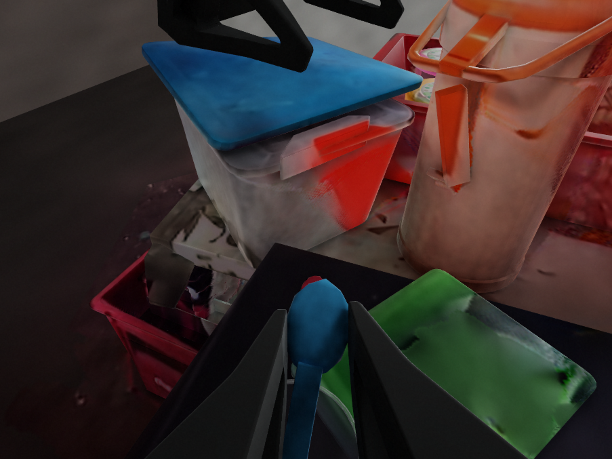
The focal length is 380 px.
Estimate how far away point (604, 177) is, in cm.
43.7
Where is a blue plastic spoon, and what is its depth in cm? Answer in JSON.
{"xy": [321, 300], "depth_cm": 10.7}
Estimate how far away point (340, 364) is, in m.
0.279
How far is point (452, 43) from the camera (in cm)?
29.7
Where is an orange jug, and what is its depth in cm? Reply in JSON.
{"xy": [564, 53], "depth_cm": 22.6}
